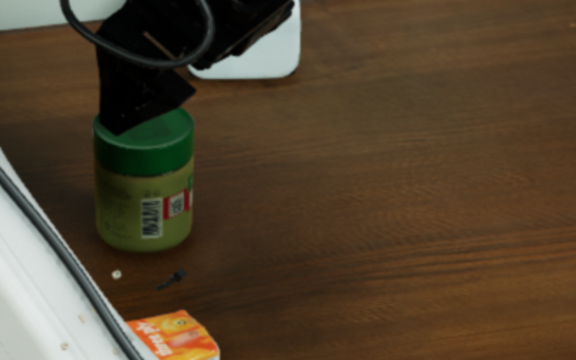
The camera is separated from the spot at column 201, row 223 by four feet.
In this photo, of the spot at column 168, row 59 and the spot at column 374, row 96, the more distant one is the spot at column 374, row 96.
The spot at column 348, row 138 has a depth from the camera of five feet.
